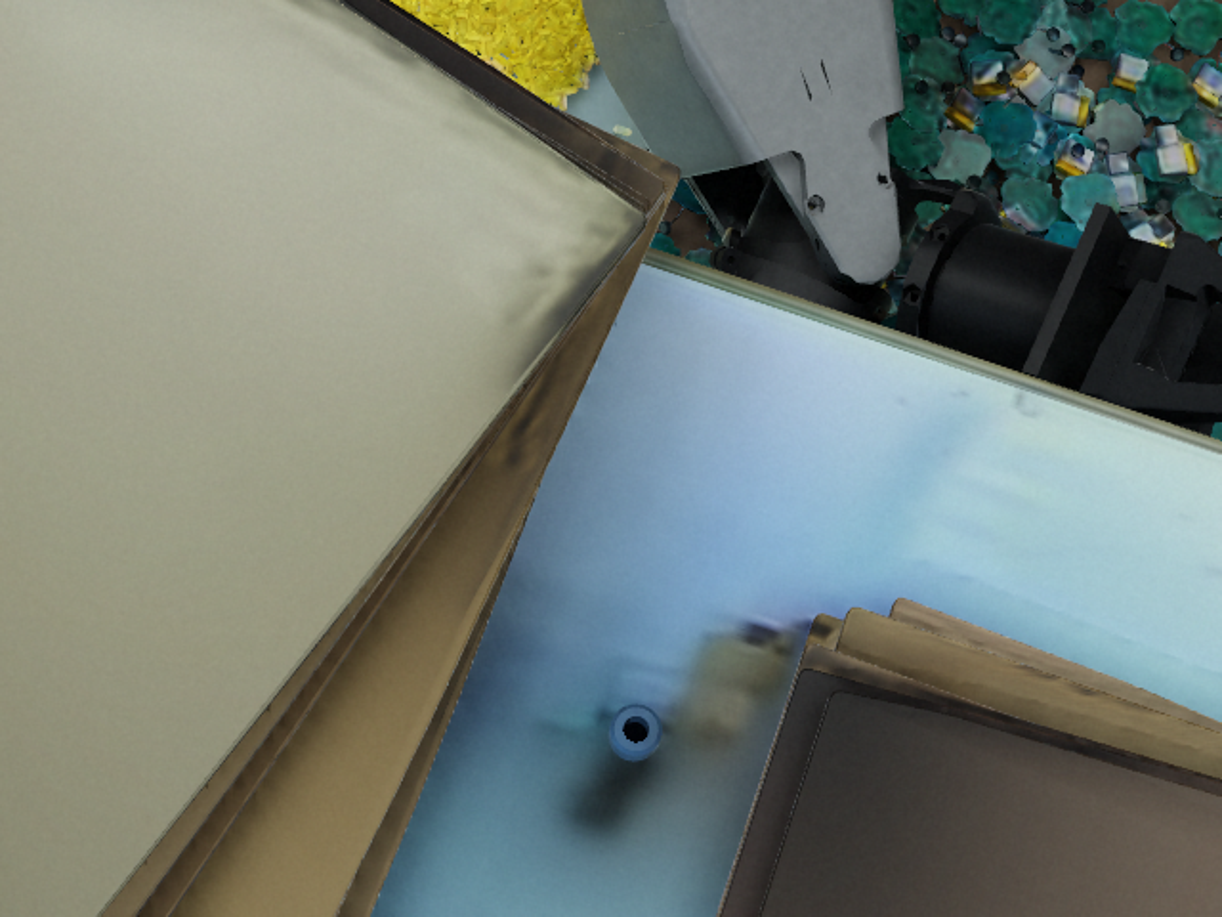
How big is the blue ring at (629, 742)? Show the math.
True span ~ 1.3 cm
Opposite edges: (626, 760), (644, 705)
Span in the image = sqrt((644 - 626)**2 + (760 - 705)**2) = 58 px
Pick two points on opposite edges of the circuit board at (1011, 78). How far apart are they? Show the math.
True span ~ 4.3 cm
Opposite edges: (956, 57), (1052, 95)
Span in the image = sqrt((1052 - 956)**2 + (95 - 57)**2) = 103 px
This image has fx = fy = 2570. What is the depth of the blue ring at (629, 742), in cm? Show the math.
Distance = focal length * true span / span in the image = 2570 * 1.3 / 58 = 57.6 cm
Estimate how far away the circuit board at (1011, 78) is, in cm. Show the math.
Distance = focal length * true span / span in the image = 2570 * 4.3 / 103 = 107.3 cm
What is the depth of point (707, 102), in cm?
93.2
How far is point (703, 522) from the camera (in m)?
0.610
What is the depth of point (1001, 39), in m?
1.080
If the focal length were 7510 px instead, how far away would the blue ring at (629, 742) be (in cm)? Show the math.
Distance = focal length * true span / span in the image = 7510 * 1.3 / 58 = 168.3 cm
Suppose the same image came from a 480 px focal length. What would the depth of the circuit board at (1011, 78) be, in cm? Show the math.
Distance = focal length * true span / span in the image = 480 * 4.3 / 103 = 20.0 cm
